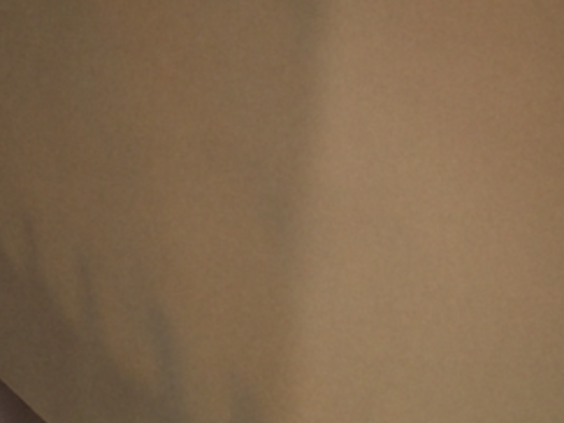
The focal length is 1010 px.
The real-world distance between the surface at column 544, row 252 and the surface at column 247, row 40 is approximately 2.8 inches.
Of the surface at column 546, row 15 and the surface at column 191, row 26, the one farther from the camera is the surface at column 191, row 26.
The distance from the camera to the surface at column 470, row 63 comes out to 5.7 inches.
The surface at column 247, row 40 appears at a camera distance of 7.4 inches.
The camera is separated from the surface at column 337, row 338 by 7.7 inches.
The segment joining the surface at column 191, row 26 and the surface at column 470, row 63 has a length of 2.9 inches.
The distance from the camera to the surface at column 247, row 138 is 7.8 inches.
